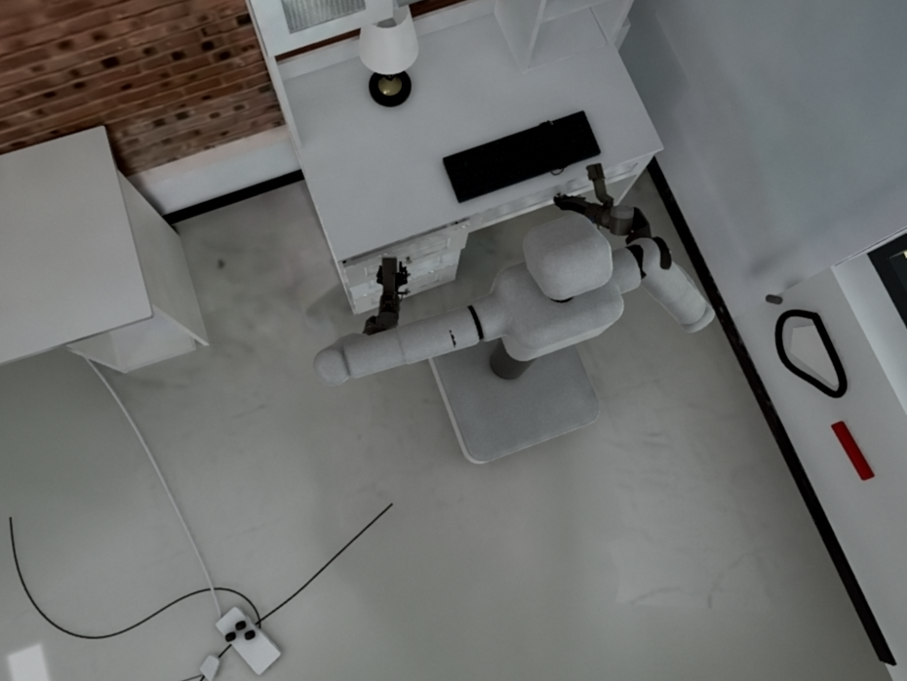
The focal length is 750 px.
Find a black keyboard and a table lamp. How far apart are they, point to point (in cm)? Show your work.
Black keyboard: at (577, 135), depth ≈ 219.2 cm
Table lamp: at (388, 60), depth ≈ 199.0 cm
Offset across the image ≈ 56.6 cm
Depth offset = 219.2 - 199.0 = 20.2 cm
Total distance = √(offset across the image² + depth offset²) = √(56.6² + 20.2²) = 60.1 cm
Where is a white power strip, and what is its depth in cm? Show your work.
Location: (264, 653)
Edges: (225, 615), (270, 664)
Apparent size = √((270 - 225)² + (664 - 615)²) = 67 px
True size ≈ 22.5 cm
Distance from the camera = focal length · true size / apparent size = 750 · 22.5 / 67 = 251.9 cm
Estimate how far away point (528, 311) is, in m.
1.638
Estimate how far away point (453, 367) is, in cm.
256.4
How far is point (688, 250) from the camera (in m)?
2.908
